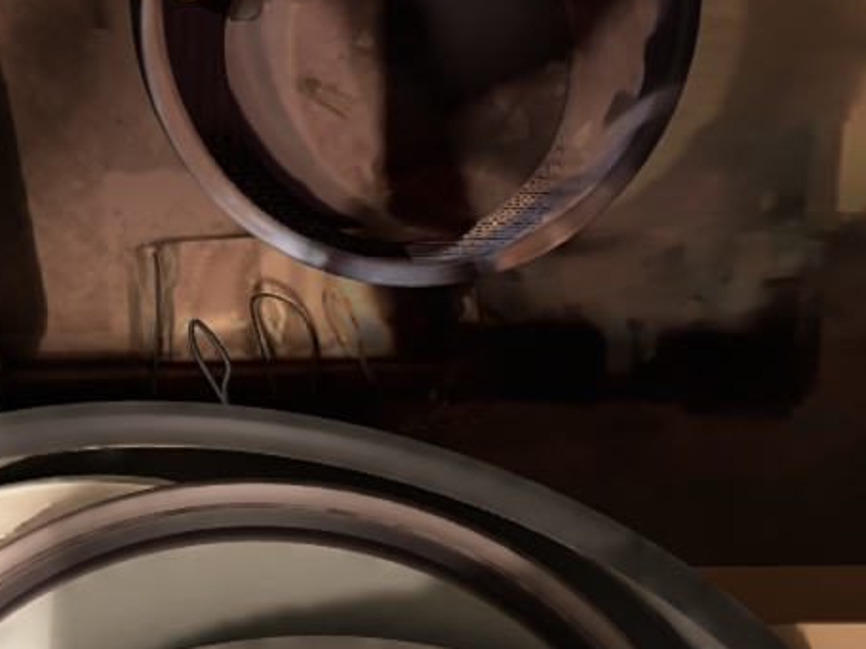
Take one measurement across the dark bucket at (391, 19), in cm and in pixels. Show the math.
Actual size ≈ 53.0 cm
Edges: (131, 28), (698, 28)
Apparent size = 698 - 131 = 567 px
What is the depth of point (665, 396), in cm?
102.4
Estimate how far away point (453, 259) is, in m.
0.755
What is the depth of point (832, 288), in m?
1.005
